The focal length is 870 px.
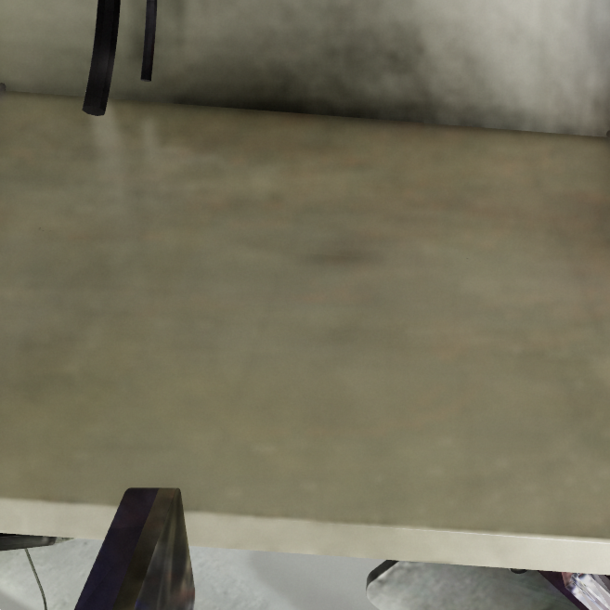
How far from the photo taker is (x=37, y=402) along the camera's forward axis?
0.654ft

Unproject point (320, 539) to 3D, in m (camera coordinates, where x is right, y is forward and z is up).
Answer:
(0.003, 0.168, -0.043)

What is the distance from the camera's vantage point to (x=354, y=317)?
238mm

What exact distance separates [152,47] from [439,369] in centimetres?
17.9

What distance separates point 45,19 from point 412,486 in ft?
1.098

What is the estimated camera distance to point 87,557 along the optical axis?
77.22 inches

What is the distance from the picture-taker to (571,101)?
0.409 meters

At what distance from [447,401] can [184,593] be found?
0.091 m

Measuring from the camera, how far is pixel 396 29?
0.404m

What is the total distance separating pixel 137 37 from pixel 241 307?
0.231 meters

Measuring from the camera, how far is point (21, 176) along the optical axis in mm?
328

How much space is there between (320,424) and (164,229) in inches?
4.65

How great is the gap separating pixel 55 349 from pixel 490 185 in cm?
19.0

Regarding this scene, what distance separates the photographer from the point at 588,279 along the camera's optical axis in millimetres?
264

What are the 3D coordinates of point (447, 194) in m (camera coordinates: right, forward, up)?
(0.055, 0.329, 0.043)

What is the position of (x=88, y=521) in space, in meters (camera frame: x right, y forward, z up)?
(-0.039, 0.172, -0.039)

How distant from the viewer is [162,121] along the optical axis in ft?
1.326

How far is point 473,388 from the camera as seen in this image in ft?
0.680
